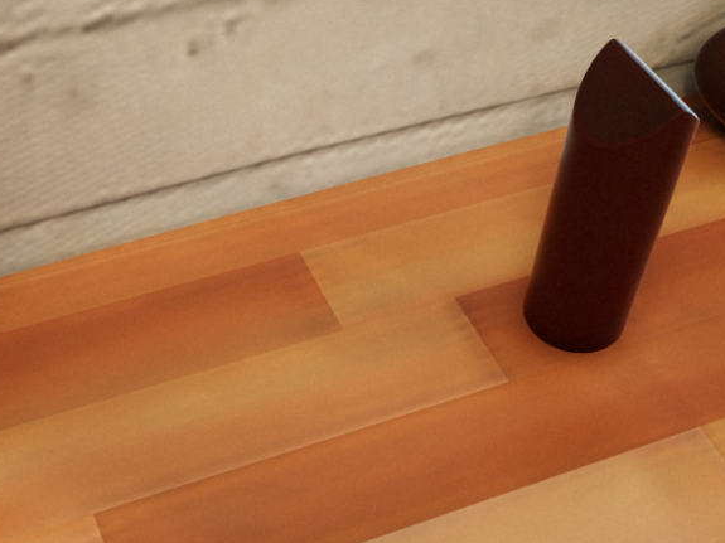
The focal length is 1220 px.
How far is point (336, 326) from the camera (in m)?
0.312
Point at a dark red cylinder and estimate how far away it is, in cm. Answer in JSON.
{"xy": [610, 184], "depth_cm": 26.5}
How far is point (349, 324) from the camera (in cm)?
31.3
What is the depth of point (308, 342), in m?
0.309
